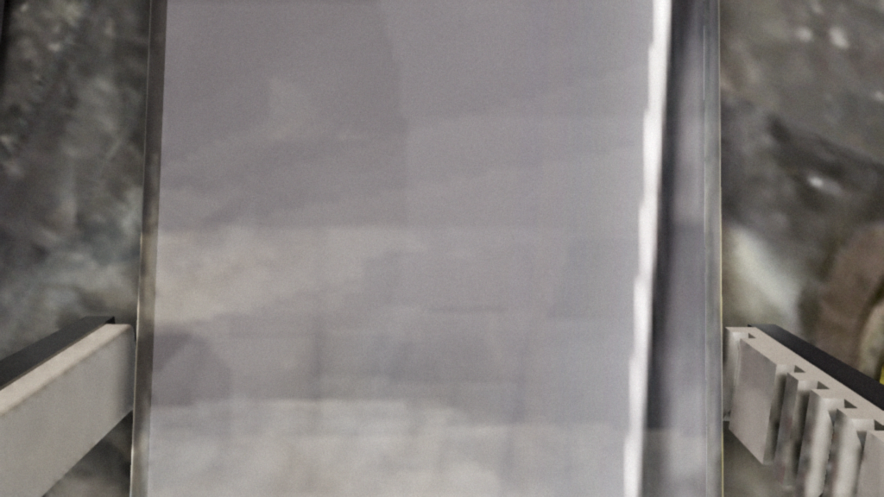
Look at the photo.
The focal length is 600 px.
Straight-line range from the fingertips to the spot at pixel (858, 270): 3 in.
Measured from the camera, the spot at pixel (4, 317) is 4 in away.
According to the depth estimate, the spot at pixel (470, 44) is 3 in from the camera.
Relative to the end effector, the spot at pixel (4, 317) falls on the left.
